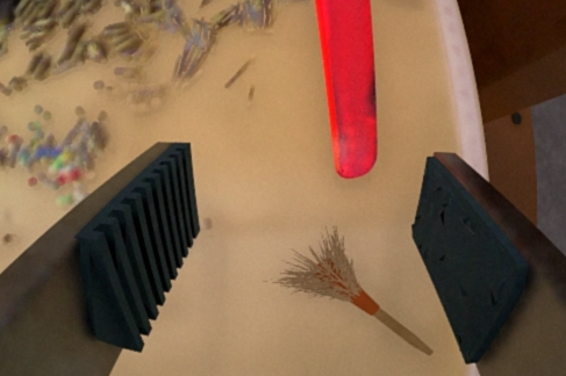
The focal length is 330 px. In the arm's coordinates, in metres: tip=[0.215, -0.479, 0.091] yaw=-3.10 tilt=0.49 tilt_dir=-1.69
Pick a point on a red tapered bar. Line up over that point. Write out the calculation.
Red tapered bar: at (349, 33)
Where the gripper would land: (294, 194)
Gap right in the image ≈ 0.016 m
Gap up in the image ≈ 0.058 m
Image right, in the arm's axes = (cos(yaw), sin(yaw)) = (cos(-3.10), sin(-3.10)) = (-0.999, -0.042)
Image up, in the arm's axes = (-sin(yaw), cos(yaw)) = (0.042, -0.999)
Move = gap right × image right + gap up × image up = 0.016 × (-0.999, -0.042) + 0.058 × (0.042, -0.999) = (-0.014, -0.059) m
Goal = tip + move = (0.215, -0.479) + (-0.014, -0.059) = (0.201, -0.538) m
Length of the move = √((-0.014)² + (-0.059)²) = 0.061 m
Lined up before moving (within 0.02 m)? 0.061 ≥ 0.02, so no
